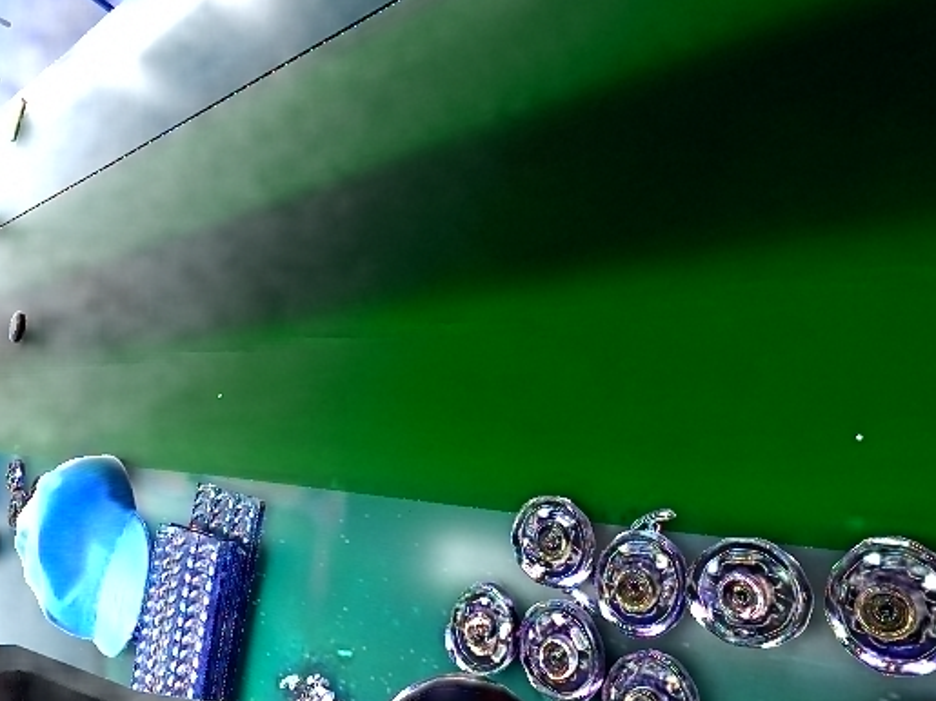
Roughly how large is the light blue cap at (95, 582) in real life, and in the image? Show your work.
True size ≈ 20.3 cm
Edges: (56, 468), (120, 653)
Size in pixels = √((120 − 56)² + (653 − 468)²) = 196 px
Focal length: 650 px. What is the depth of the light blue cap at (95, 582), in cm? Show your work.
Depth = focal length × true size ÷ size in pixels = 650 × 20.3 ÷ 196 = 67.3 cm
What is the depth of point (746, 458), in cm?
31.6
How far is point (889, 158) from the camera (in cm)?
29.7
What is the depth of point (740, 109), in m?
0.345
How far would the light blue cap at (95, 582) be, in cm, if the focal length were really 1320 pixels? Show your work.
Depth = focal length × true size ÷ size in pixels = 1320 × 20.3 ÷ 196 = 136.7 cm
